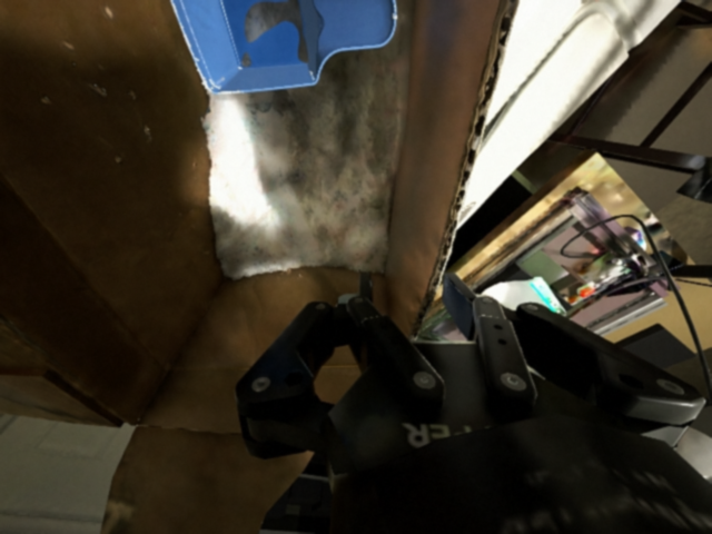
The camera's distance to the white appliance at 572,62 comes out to twenty-eight centimetres.
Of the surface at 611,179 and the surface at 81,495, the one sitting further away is the surface at 81,495.
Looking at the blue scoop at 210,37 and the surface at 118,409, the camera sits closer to the surface at 118,409.
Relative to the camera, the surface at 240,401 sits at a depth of seven centimetres.
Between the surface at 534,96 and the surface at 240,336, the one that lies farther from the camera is the surface at 534,96.
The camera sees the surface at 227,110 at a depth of twenty-one centimetres.
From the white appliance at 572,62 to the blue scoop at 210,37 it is thirty-seven centimetres.
